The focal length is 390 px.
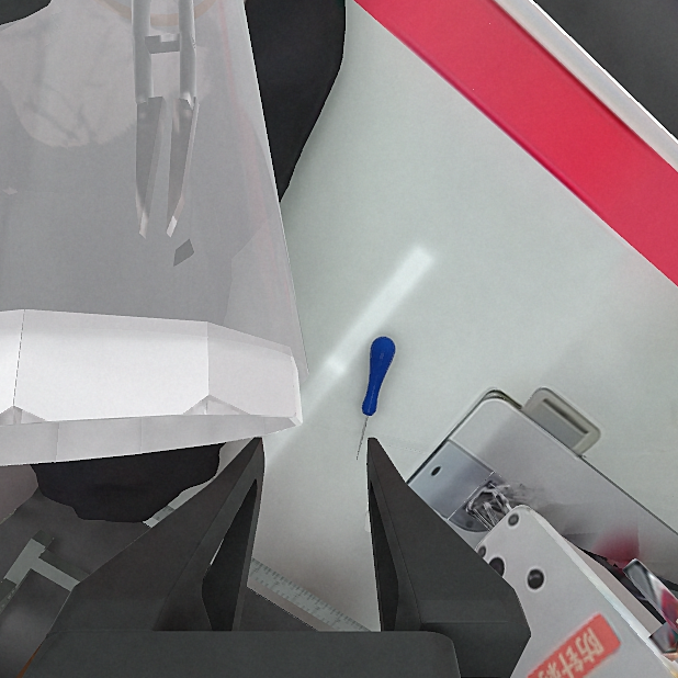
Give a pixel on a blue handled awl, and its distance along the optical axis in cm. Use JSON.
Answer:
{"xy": [384, 347], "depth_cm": 31.5}

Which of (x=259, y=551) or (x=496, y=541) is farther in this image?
(x=259, y=551)

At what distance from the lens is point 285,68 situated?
247 mm

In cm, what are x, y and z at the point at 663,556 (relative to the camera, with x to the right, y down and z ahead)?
(31.7, 21.3, 38.3)

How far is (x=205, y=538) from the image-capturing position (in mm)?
89

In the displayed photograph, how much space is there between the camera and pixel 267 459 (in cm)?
36.1

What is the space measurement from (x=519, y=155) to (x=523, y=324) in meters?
0.14

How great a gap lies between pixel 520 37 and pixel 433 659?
1.210 ft

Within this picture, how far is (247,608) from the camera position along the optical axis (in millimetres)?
1312

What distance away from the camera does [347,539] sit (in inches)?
14.98

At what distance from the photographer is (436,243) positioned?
1.038 feet

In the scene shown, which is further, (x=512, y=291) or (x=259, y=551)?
(x=259, y=551)

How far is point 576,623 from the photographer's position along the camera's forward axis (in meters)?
0.21

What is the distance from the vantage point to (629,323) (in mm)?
331

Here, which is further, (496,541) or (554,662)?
(496,541)

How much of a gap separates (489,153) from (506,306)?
12.3 cm

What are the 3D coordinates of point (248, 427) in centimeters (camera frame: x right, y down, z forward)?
(-2.5, 2.4, 10.6)
